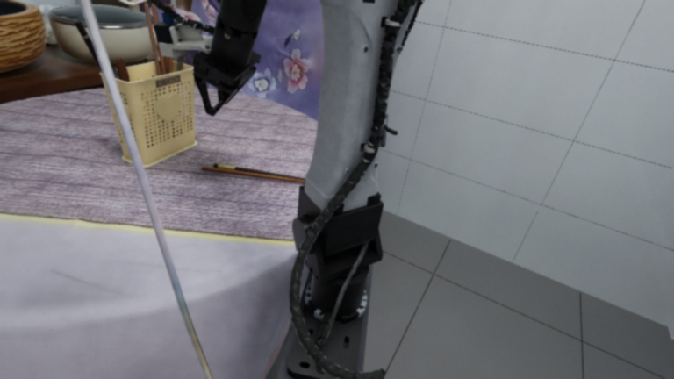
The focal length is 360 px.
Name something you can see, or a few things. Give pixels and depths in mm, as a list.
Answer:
- lamp stand (120, 106): 152 mm
- brown chopstick (160, 74): 682 mm

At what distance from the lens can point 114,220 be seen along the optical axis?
1.737ft

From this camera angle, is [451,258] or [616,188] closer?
[616,188]

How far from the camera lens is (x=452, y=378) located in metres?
1.217

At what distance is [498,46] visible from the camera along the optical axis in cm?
141.9

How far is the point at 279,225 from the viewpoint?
566mm

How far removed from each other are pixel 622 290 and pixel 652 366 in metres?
0.310

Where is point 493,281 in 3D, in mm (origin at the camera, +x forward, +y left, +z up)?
(1642, -707, -414)

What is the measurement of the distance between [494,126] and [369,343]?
1.020 m

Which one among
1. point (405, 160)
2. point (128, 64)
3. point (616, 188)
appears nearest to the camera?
point (128, 64)

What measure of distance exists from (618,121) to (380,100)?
56.83 inches

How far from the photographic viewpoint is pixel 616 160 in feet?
4.528

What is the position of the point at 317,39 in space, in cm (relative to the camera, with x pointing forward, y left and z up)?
(143.2, 7.8, 58.9)

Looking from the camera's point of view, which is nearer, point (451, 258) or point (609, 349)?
point (609, 349)

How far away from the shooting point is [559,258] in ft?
5.390

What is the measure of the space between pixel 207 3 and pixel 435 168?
1.285m

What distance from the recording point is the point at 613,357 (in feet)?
4.486

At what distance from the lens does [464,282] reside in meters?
1.615
